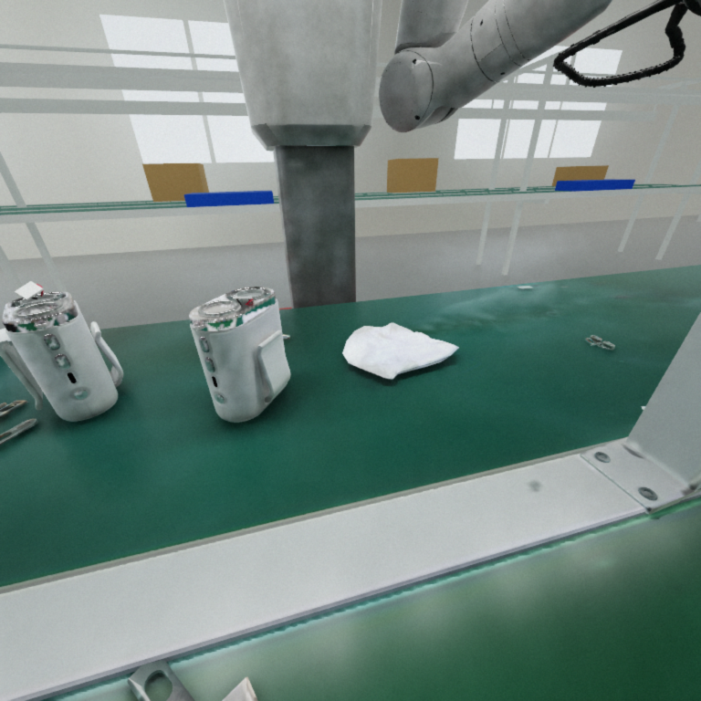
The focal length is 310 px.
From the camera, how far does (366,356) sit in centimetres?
28.4

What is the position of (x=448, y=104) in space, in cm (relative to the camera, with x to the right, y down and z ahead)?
(14.6, -36.7, 46.6)

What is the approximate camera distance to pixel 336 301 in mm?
482

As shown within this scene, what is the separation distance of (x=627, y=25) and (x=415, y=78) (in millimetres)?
279

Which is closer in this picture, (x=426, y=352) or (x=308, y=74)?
(x=426, y=352)

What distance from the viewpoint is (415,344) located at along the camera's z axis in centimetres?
29.6

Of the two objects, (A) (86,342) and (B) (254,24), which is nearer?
(A) (86,342)

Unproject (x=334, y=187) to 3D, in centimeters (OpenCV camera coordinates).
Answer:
(-2.1, -21.2, 40.6)

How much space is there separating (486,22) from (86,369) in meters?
0.56

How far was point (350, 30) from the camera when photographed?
321 mm

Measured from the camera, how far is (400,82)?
473mm

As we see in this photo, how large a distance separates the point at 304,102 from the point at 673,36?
0.34 m

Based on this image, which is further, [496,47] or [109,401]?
[496,47]

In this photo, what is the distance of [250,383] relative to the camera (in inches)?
8.43

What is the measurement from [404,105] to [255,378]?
1.659 ft

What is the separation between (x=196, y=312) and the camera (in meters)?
0.20

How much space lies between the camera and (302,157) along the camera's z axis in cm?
38.2
